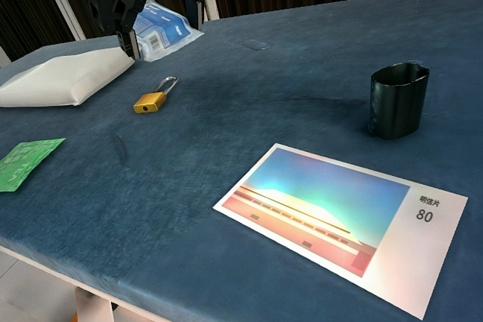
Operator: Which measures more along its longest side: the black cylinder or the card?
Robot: the card
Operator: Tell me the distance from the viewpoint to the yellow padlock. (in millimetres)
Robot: 402 mm
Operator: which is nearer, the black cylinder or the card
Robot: the card
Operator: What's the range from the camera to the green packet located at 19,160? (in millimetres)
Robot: 384 mm
